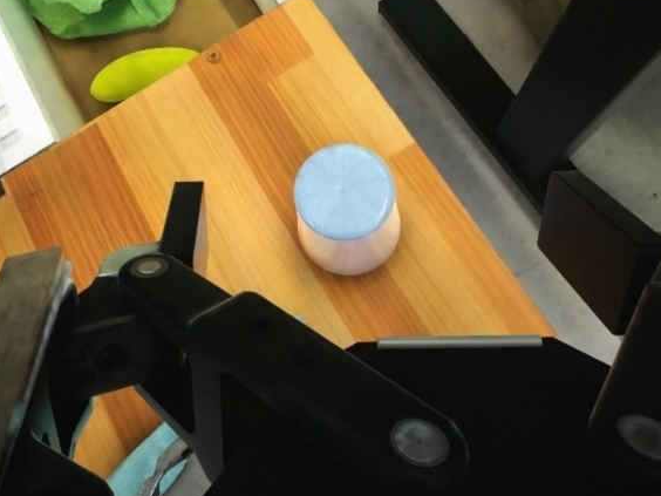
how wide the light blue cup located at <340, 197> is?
Looks like 1.5 inches.
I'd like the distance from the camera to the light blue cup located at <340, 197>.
9.3 inches.
